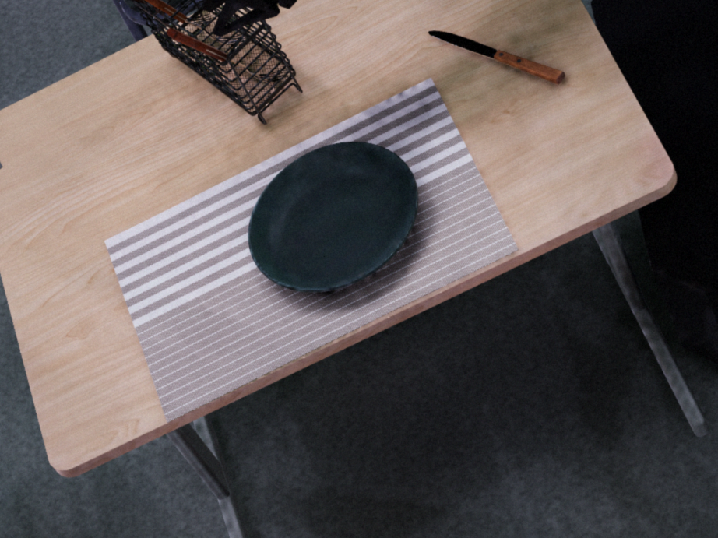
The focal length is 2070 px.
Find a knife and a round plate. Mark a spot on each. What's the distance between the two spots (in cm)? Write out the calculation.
Knife: at (544, 75), depth ≈ 245.1 cm
Round plate: at (335, 240), depth ≈ 243.0 cm
Offset in the image plane ≈ 31.8 cm
Depth offset = 245.1 - 243.0 = 2.1 cm
Total distance = √(offset in the image plane² + depth offset²) = √(31.8² + 2.1²) = 31.9 cm
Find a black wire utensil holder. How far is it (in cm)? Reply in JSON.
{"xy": [177, 52], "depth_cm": 262.6}
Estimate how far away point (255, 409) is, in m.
3.120
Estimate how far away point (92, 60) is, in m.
3.656
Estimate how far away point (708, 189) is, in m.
2.739
